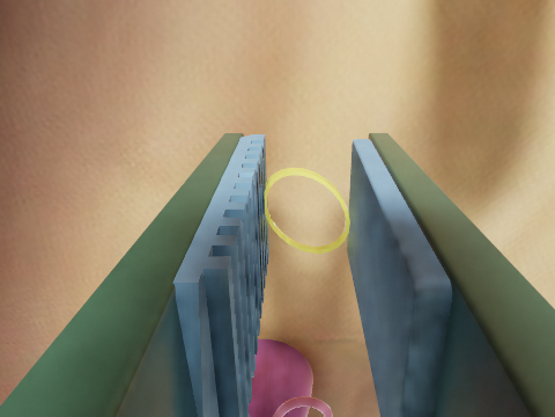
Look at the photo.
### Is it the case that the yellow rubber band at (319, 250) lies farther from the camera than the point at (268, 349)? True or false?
False

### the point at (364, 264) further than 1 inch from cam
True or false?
True

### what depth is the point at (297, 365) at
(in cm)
15.2 centimeters

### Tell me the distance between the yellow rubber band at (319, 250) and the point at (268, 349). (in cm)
8.3 centimeters

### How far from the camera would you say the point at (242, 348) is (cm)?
4.5 centimeters

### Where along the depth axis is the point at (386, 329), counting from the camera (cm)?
4.6 centimeters

